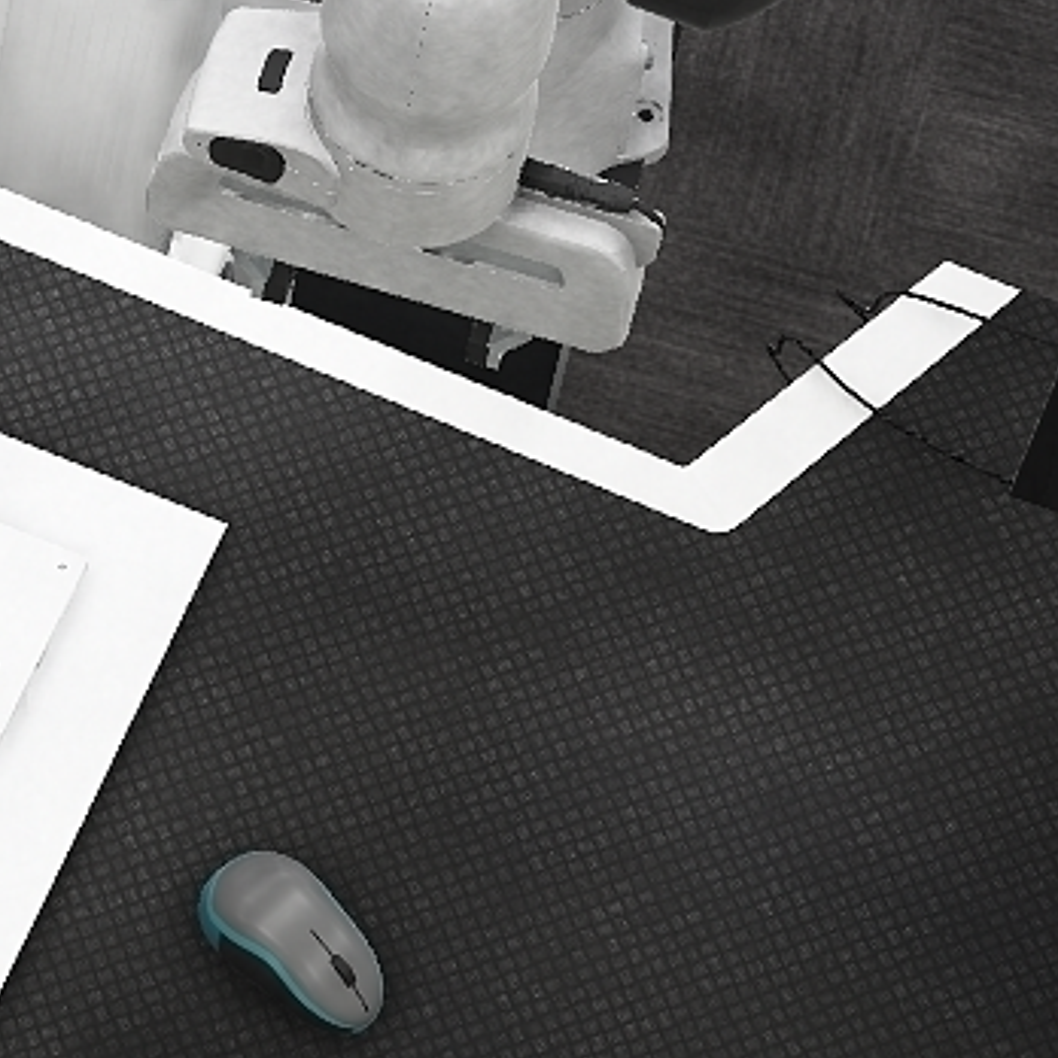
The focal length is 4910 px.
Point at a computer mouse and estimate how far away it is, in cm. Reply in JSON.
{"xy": [332, 992], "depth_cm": 216.0}
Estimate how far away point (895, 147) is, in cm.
337.5
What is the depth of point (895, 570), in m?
2.320
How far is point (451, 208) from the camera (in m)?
1.878
